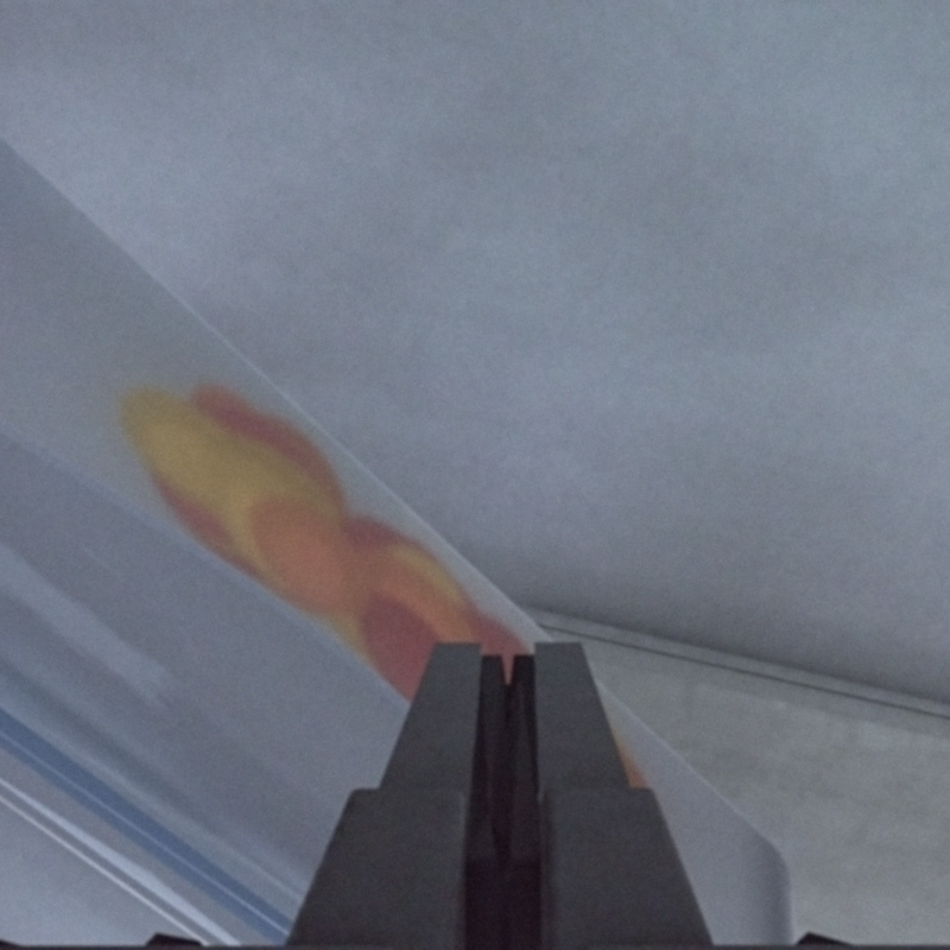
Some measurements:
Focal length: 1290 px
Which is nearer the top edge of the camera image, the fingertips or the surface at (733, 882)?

The fingertips are nearer the top of the camera image than the surface at (733, 882).

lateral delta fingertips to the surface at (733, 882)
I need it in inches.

The TCP must translate sideways to align with the surface at (733, 882), by 1.2 inches right.

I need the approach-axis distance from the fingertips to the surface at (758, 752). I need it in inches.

The gripper's remaining advance to be level with the surface at (758, 752) is 10.5 inches.

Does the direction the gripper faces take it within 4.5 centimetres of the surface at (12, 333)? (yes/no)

no

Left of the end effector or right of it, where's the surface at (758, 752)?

In the photo, the surface at (758, 752) is found to the right of the gripper.

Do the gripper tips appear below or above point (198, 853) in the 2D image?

The gripper tips appear above point (198, 853) in the 2D image.

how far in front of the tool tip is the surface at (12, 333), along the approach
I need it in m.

The approach-axis offset between the TCP and the surface at (12, 333) is 0.015 metres.

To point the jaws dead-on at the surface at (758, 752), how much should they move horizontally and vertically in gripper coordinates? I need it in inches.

Aligning the claw with the surface at (758, 752) in the gripper's frame takes 3.0 inches right and 5.0 inches down.

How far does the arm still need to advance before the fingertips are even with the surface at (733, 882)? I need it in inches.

The axial distance from the jaws to the surface at (733, 882) is 1.8 inches.

